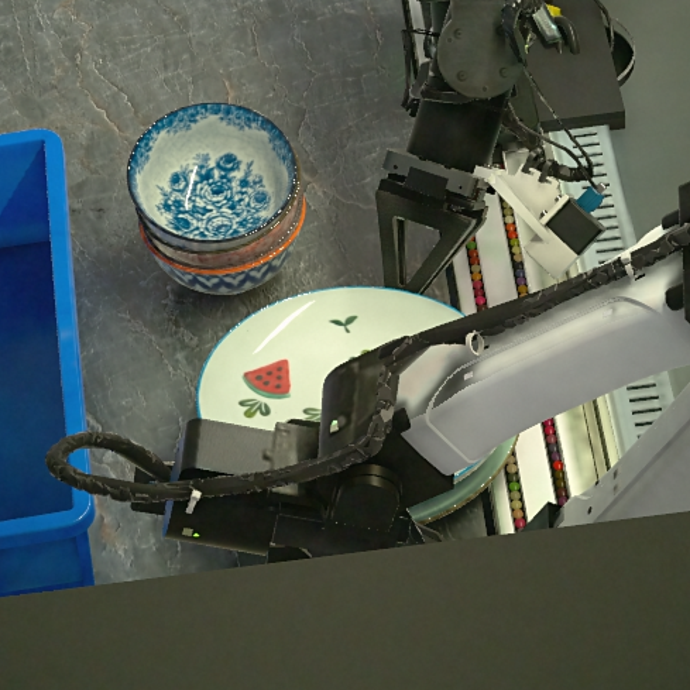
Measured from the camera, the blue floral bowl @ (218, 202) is 1.97 m away.
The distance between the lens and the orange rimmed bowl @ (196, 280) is 1.94 m.
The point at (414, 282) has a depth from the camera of 1.89 m.
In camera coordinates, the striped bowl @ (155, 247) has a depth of 1.94 m.
